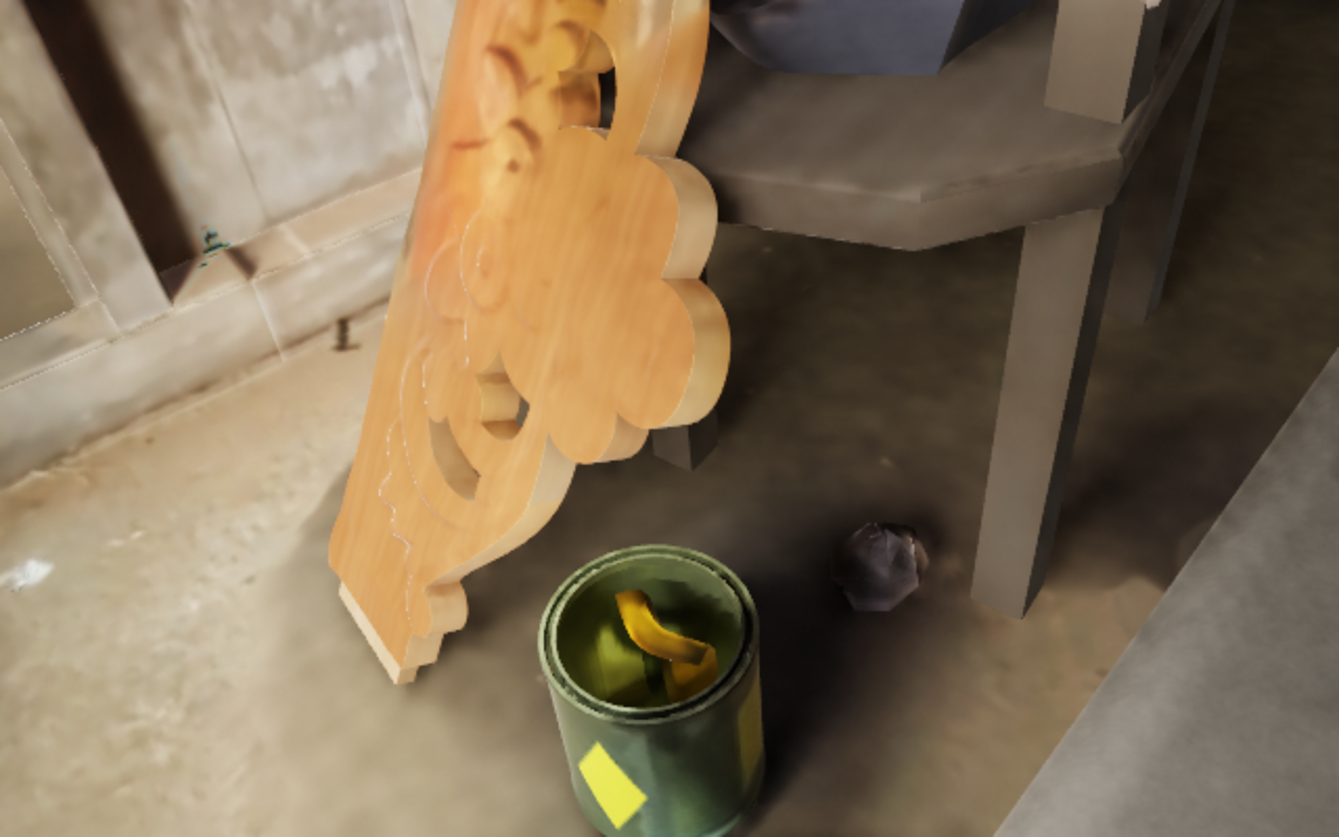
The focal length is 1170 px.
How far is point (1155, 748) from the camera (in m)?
0.43
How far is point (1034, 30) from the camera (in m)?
0.56
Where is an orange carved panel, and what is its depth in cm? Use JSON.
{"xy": [605, 340], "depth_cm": 50.9}
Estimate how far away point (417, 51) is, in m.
0.97
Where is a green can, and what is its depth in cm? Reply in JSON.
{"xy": [645, 637], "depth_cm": 58.9}
